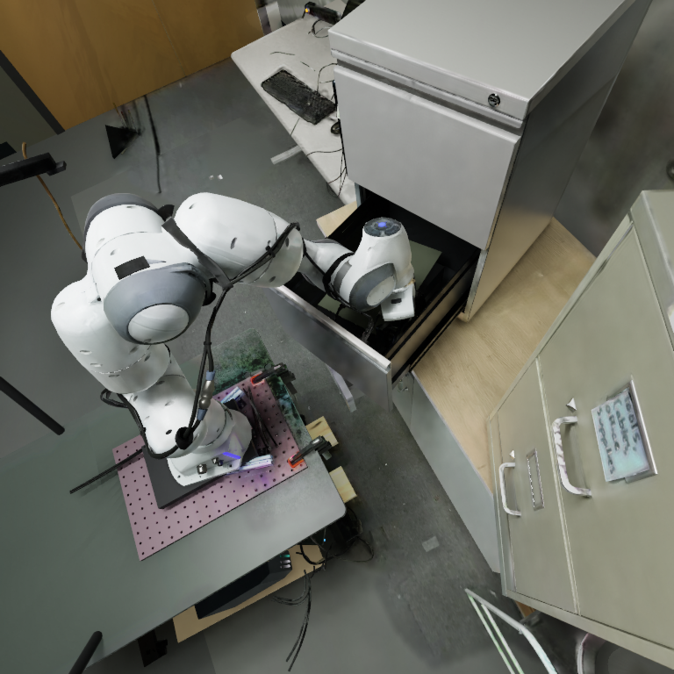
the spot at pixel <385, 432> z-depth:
77.5 in
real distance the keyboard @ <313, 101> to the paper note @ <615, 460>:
81.1 in
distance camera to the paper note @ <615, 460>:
16.6 in
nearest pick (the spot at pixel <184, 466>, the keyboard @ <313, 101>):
the spot at pixel <184, 466>
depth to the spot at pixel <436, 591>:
65.5 in
